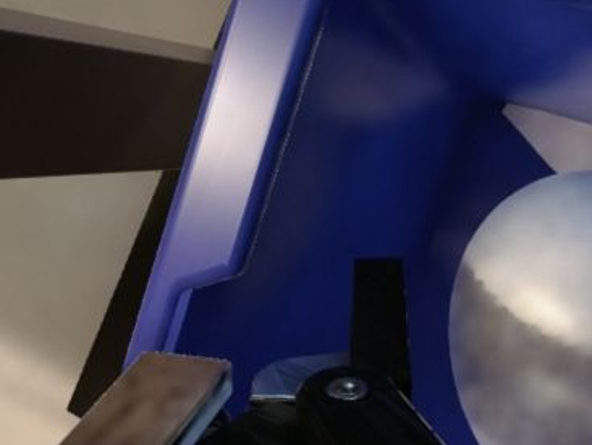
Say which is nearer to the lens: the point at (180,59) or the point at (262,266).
point at (262,266)
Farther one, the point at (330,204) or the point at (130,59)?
point at (130,59)
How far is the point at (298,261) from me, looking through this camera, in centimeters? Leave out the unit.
17
